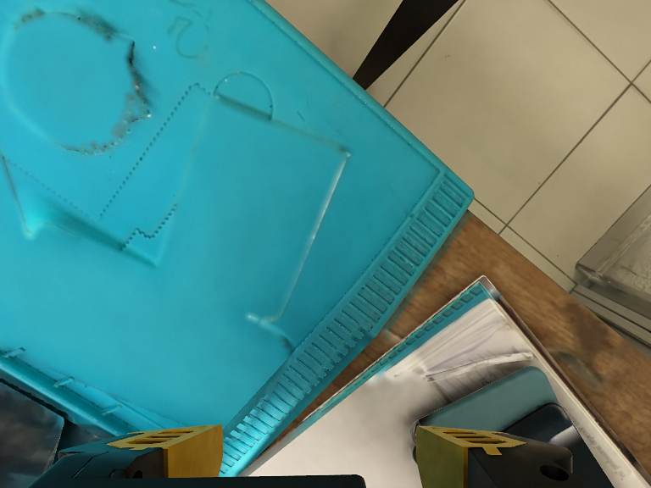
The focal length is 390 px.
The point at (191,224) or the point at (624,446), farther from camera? the point at (624,446)
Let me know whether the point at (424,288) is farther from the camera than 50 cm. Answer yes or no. no
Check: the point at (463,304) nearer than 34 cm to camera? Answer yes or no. yes
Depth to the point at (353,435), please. 22.5 cm
